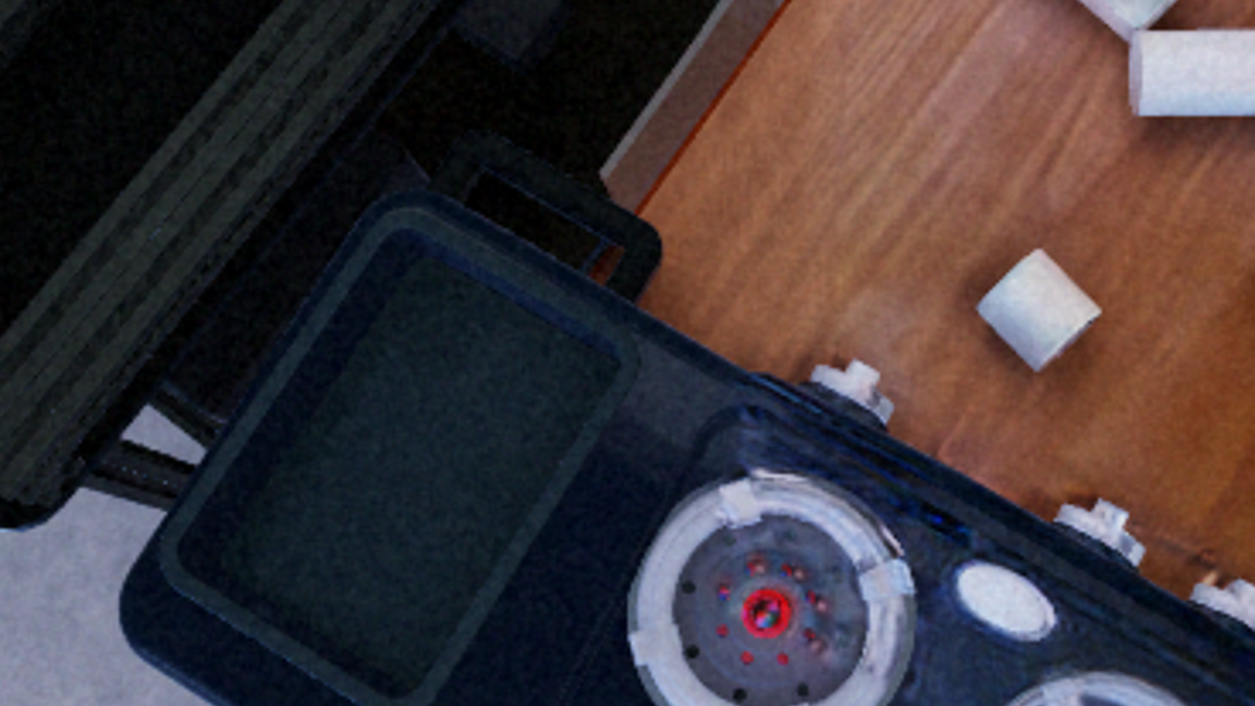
- the short cylinder at <1038, 301> measured width: 2.9 centimeters
